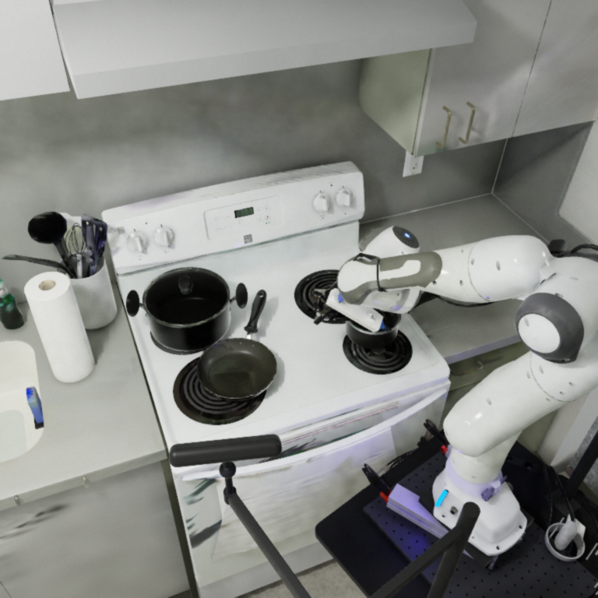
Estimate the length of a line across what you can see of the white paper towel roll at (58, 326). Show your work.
Real size ≈ 10.2 cm
Opposite edges: (39, 334), (81, 319)
Size in the image = sqrt((81 - 39)^2 + (334 - 319)^2) = 45 px
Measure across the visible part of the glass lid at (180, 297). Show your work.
Real size ≈ 22.8 cm
Opposite edges: (142, 297), (229, 297)
Size in the image = 229 - 142 = 87 px
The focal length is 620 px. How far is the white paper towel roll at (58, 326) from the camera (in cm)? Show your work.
Distance = focal length * real size / size in the image = 620 * 10.2 / 45 = 140.5 cm
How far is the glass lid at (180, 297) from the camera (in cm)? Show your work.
Distance = focal length * real size / size in the image = 620 * 22.8 / 87 = 162.5 cm
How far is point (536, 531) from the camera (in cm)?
148.1
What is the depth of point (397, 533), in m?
1.469
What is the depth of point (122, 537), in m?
1.652
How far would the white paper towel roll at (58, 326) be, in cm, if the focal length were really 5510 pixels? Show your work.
Distance = focal length * real size / size in the image = 5510 * 10.2 / 45 = 1248.9 cm
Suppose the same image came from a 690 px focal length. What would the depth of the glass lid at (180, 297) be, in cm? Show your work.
Distance = focal length * real size / size in the image = 690 * 22.8 / 87 = 180.8 cm
